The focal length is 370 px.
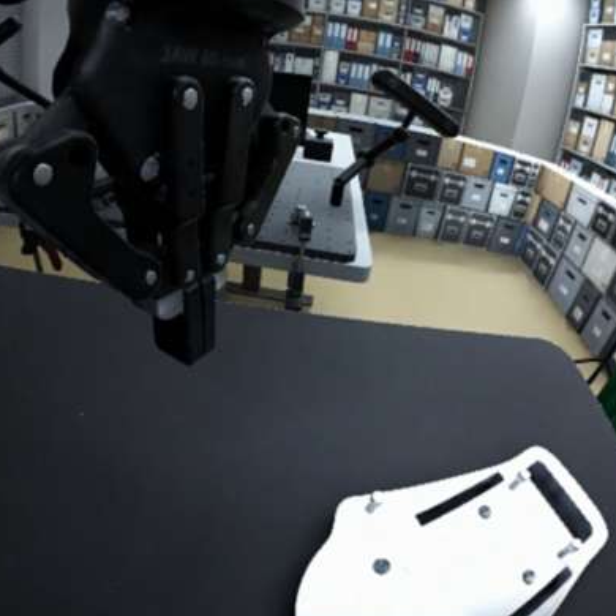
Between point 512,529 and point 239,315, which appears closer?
point 512,529

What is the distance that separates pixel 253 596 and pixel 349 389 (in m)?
0.221

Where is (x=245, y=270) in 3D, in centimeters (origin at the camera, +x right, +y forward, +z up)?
(-27.6, 163.5, 16.4)

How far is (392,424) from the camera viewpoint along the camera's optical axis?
1.125ft

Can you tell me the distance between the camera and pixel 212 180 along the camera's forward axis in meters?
0.118

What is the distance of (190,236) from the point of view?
0.370 ft

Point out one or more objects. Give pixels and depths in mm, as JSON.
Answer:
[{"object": "metal mounting plate", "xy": [371, 556], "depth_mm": 218}]

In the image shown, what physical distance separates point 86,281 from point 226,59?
0.452 m

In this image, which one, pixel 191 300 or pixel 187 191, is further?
pixel 191 300

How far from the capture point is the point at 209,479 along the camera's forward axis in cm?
27.0

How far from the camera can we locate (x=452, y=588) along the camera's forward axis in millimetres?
198

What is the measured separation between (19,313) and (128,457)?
26.4 cm

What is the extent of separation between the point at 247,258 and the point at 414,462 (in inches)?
13.18

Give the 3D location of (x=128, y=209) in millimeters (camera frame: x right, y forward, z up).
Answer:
(-59, 110, 32)

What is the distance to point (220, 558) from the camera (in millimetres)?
219

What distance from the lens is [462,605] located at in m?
0.186

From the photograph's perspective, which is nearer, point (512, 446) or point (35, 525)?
point (35, 525)

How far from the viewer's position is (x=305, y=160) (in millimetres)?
962
